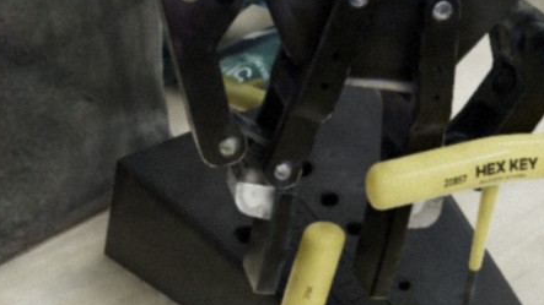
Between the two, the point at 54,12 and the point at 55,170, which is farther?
the point at 55,170

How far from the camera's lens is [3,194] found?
42.7cm

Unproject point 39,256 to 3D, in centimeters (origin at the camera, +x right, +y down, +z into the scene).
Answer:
(-10.5, 4.7, 43.9)

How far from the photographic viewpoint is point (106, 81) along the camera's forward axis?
0.446 metres

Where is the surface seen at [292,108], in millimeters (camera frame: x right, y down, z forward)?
(6, -13, 283)

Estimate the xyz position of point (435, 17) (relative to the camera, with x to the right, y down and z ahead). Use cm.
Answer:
(4.7, -3.9, 27.9)

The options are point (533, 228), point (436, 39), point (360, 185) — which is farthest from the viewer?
point (533, 228)

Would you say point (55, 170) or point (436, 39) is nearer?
point (436, 39)

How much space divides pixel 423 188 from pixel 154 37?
219mm

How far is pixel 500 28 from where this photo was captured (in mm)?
307

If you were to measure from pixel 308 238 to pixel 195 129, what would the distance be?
59mm

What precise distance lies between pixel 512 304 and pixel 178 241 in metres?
0.135

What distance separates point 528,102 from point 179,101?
27.4 cm

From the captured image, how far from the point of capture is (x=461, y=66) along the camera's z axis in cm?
55.0

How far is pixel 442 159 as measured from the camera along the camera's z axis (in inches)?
11.05

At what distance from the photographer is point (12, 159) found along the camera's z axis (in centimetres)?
42.3

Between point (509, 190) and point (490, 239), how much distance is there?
0.038 meters

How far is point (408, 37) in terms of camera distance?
28.7 cm

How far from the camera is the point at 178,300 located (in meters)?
0.404

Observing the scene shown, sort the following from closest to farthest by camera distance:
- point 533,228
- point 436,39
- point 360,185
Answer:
point 436,39 < point 360,185 < point 533,228

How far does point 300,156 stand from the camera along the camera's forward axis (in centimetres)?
29.1

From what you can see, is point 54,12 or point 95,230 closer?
point 54,12

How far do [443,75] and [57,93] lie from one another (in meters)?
0.201
